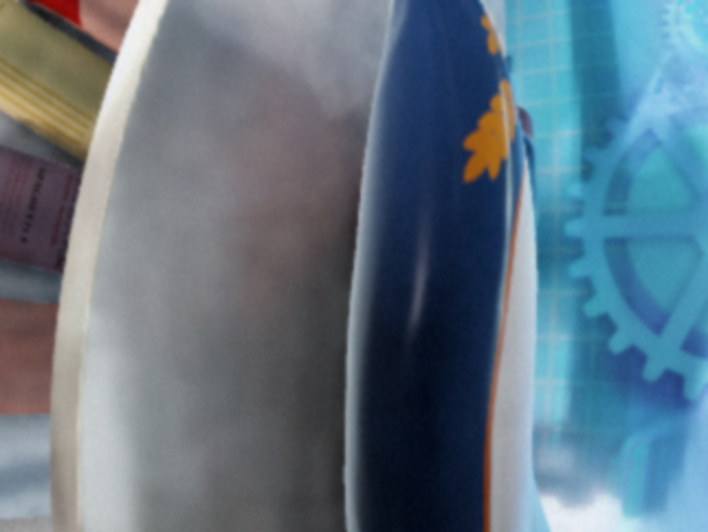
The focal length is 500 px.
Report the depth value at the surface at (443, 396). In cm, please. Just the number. 7.2
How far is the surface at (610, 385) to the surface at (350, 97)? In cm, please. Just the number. 32.4
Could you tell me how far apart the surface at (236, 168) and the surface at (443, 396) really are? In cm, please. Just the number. 6.3
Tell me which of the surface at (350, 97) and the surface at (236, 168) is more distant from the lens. surface at (350, 97)
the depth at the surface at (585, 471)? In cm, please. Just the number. 34.1
